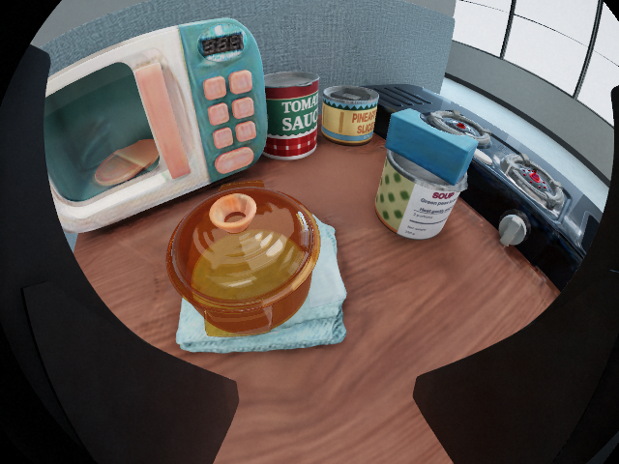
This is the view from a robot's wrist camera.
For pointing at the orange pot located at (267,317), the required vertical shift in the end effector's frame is up.
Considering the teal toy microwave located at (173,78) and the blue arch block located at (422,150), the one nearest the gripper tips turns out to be the blue arch block.
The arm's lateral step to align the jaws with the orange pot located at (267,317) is 26 mm left.
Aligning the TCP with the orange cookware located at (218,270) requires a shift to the left.
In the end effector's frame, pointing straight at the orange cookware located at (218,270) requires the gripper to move up.
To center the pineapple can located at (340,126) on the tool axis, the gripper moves 29 mm right and 173 mm up.
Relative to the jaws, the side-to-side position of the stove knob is 175 mm right.
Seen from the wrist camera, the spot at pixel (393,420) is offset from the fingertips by 39 mm right.
